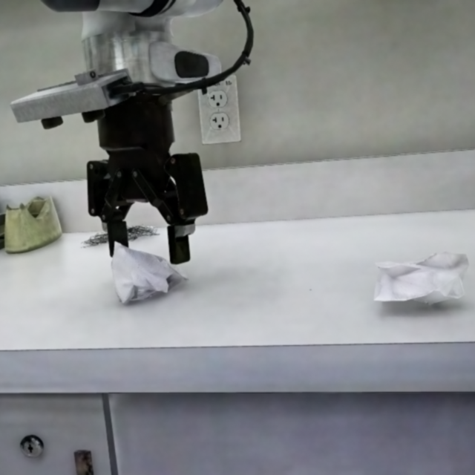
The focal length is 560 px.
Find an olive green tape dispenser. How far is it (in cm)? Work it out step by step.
Pixel: (16, 232)
Endpoints: (23, 204), (35, 249)
Size in pixels = sqrt((35 - 23)^2 + (249 - 204)^2) = 47 px
Real size ≈ 7.6 cm
Distance = focal length * real size / size in pixels = 560 * 7.6 / 47 = 90.6 cm
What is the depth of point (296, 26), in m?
0.965
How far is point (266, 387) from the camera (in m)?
0.430
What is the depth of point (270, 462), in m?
0.471
